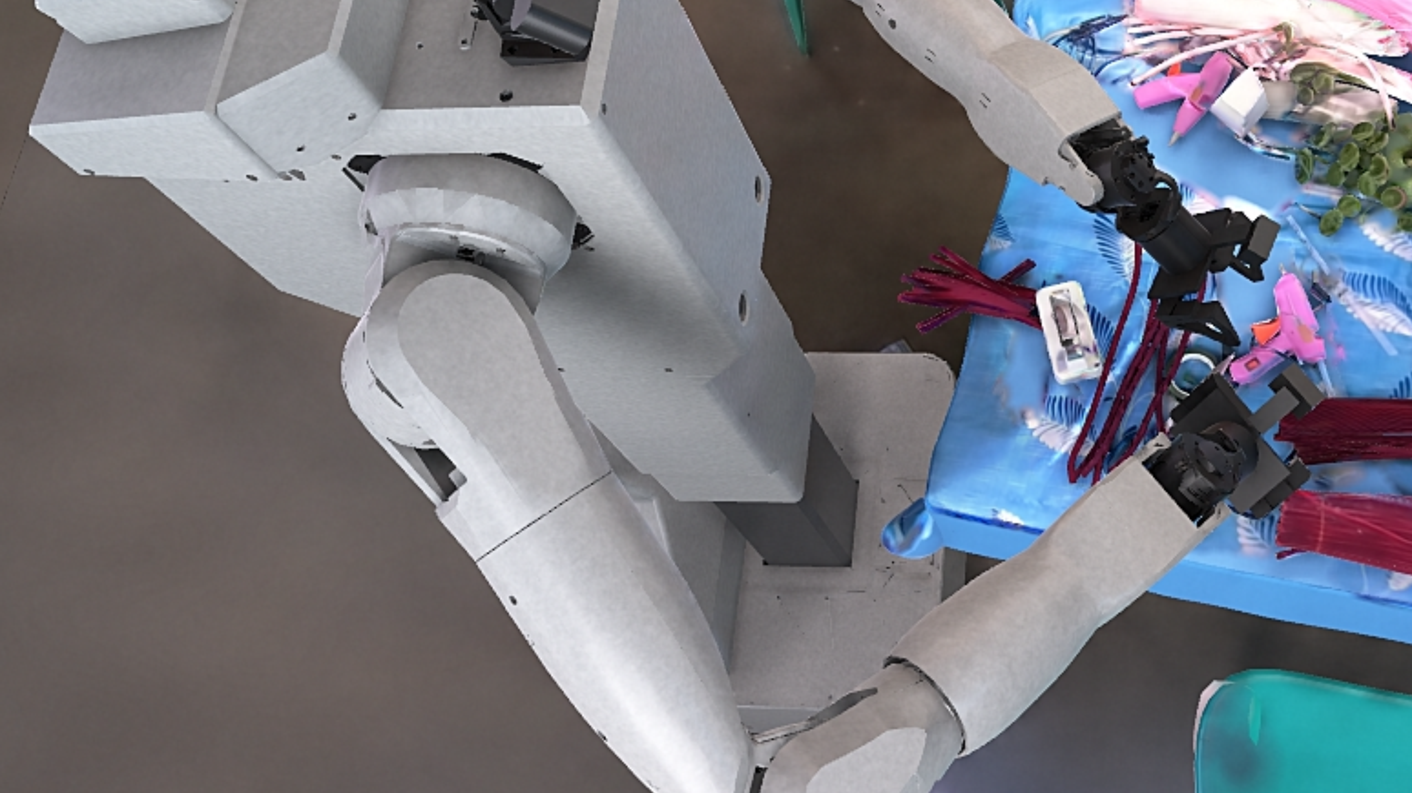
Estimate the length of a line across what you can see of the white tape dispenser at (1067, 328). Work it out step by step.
Physical size ~ 10.7 cm
Endpoints: (1056, 284), (1080, 380)
Apparent size = sqrt((1080 - 1056)**2 + (380 - 284)**2) = 99 px
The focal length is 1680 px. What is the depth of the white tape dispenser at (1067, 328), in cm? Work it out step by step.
Depth = focal length * physical size / apparent size = 1680 * 10.7 / 99 = 181.6 cm
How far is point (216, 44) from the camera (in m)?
1.11
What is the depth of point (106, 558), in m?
2.69
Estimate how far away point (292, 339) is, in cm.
282.8
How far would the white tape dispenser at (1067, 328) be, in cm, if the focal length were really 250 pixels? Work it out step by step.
Depth = focal length * physical size / apparent size = 250 * 10.7 / 99 = 27.0 cm
